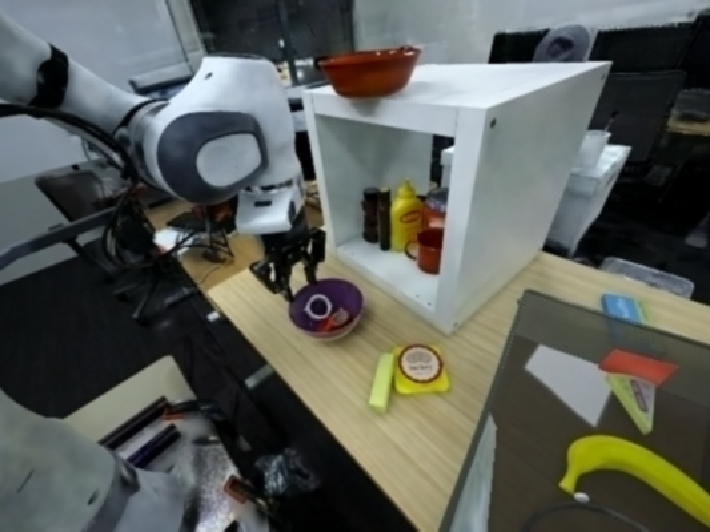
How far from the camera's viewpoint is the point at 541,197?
585mm

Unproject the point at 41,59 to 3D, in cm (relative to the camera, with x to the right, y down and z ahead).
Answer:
(-26.9, -17.8, 24.8)

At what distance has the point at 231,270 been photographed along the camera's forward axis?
1057 millimetres

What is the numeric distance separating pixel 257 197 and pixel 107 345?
208.2 cm

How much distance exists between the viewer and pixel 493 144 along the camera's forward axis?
0.377m

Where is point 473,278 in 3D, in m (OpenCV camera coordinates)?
(0.218, 0.022, 0.541)

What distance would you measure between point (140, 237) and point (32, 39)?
6.039ft

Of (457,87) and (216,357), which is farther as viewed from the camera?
(216,357)

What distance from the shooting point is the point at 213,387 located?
4.914ft

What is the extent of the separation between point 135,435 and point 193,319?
1493 millimetres

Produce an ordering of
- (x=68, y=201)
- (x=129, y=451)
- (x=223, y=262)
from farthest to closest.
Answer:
(x=68, y=201)
(x=223, y=262)
(x=129, y=451)

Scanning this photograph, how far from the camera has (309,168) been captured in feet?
4.331

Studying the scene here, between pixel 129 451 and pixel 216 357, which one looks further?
pixel 216 357

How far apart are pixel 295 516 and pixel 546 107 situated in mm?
1401

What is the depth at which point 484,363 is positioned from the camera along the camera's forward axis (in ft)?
1.766

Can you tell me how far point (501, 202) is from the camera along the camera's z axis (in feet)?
1.551

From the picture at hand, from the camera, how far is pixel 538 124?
17.14 inches
